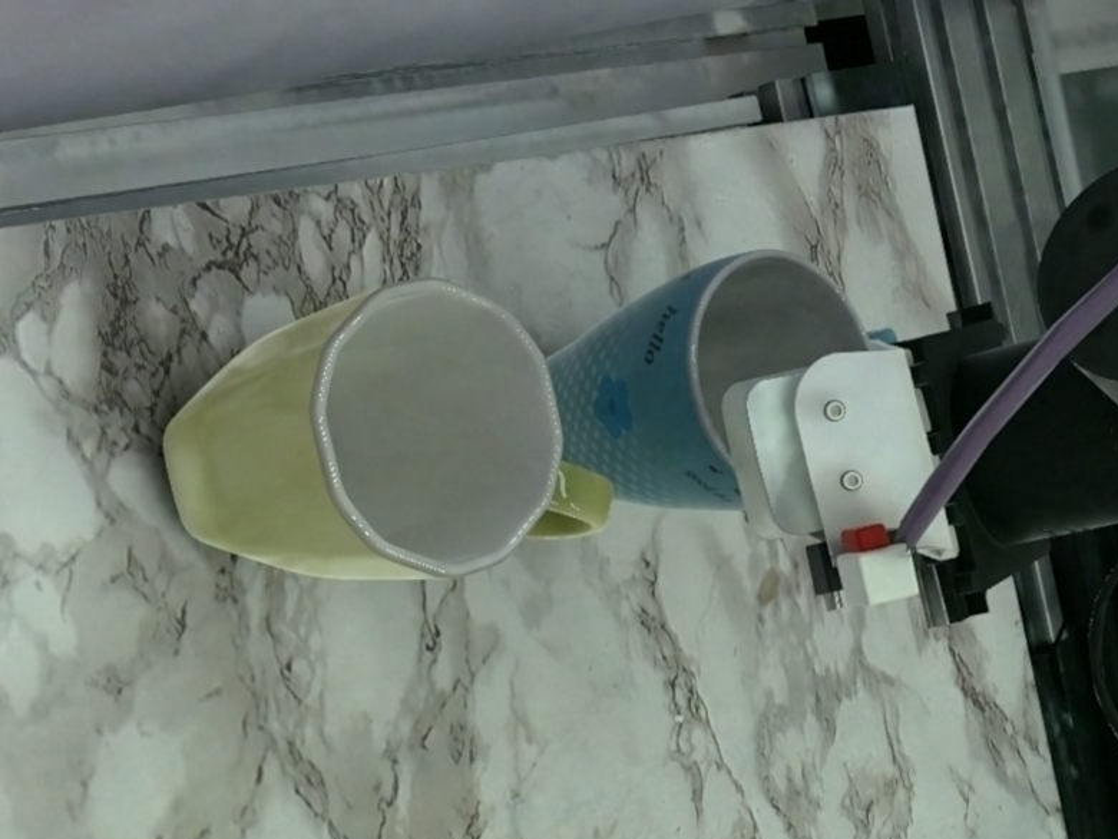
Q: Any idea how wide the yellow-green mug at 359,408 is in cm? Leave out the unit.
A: 8.2
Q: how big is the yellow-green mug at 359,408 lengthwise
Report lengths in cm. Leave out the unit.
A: 12.4
